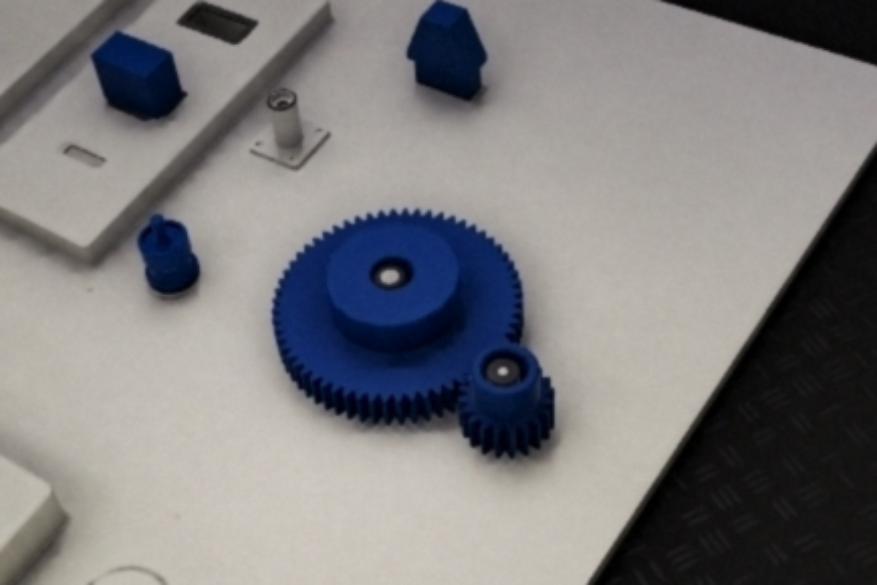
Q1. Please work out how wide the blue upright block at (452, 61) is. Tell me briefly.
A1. Somewhere near 22 mm.

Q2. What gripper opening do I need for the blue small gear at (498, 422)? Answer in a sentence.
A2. I'd say 22 mm.

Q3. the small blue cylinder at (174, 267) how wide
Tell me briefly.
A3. About 13 mm across.

